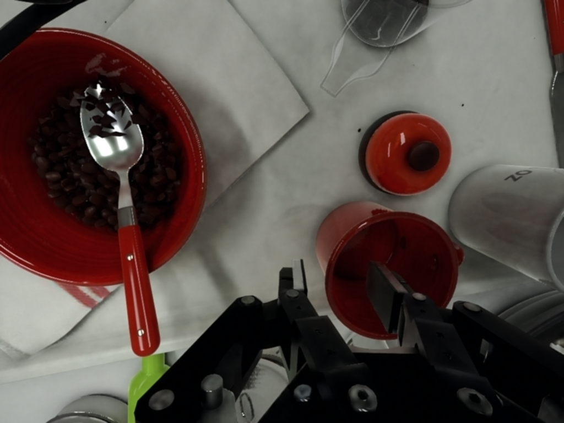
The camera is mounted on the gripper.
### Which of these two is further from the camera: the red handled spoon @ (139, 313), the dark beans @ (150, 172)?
dark beans

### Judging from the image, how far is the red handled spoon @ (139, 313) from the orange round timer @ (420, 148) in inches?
8.8

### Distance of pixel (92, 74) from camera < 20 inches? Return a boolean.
True

